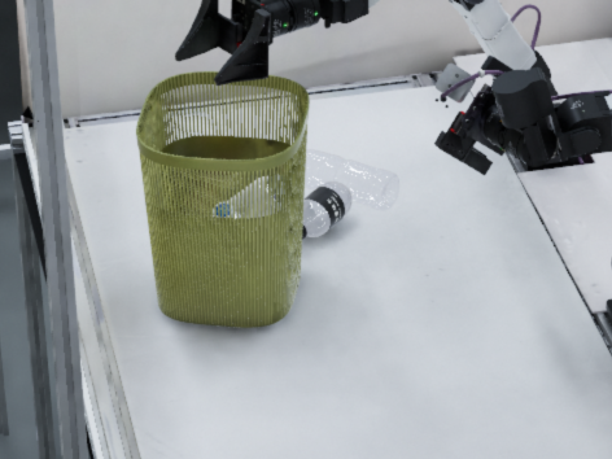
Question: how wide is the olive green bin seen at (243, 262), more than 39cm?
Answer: No

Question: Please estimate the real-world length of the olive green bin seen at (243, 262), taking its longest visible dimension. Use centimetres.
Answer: 35

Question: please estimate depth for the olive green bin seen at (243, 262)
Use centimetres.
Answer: 381

